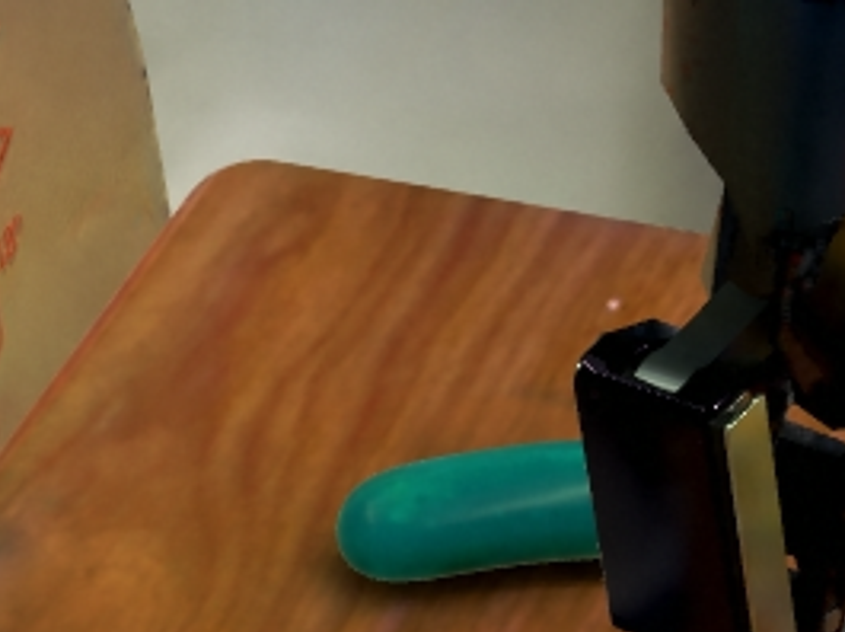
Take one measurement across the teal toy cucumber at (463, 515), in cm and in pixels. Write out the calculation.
True size ≈ 2.3 cm
Edge pixels: (456, 453), (471, 571)
Size in the image = √((471 - 456)² + (571 - 453)²) = 119 px
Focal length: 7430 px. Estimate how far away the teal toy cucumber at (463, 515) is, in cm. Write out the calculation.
Distance = focal length · true size / size in the image = 7430 · 2.3 / 119 = 143.6 cm
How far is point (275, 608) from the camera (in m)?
1.42
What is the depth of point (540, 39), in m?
3.09
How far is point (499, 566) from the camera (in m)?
1.42
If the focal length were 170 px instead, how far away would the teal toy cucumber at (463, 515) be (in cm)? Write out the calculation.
Distance = focal length · true size / size in the image = 170 · 2.3 / 119 = 3.3 cm
